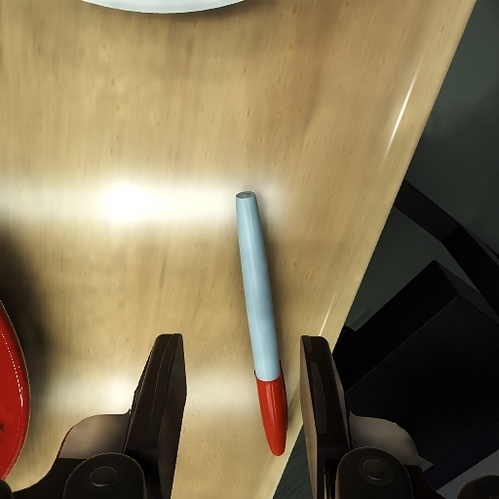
**Question:** In the gripper's own coordinates, how far up or down is the surface at [210, 5] from its approach axis? A rough figure will do.
**Answer:** 9 cm up.

**Question:** How far do the fingertips need to slide left or right to match up with the marker seen at [266, 360]? A rough figure will do.
**Answer:** 1 cm right.

**Question:** Which way is the surface at [56, 8], left or right of the gripper jaws?
**Answer:** Left.

**Question:** Looking at the image, how far left or right of the fingertips is the surface at [287, 451]? A rough figure will do.
**Answer:** 2 cm right.

**Question:** lateral offset of the surface at [210, 5] from the gripper fingers? A rough figure will do.
**Answer:** 1 cm left.

**Question:** How far is the marker seen at [266, 360] in front of your fingers, counting only the gripper's forward direction? A rough figure will do.
**Answer:** Approximately 6 cm.

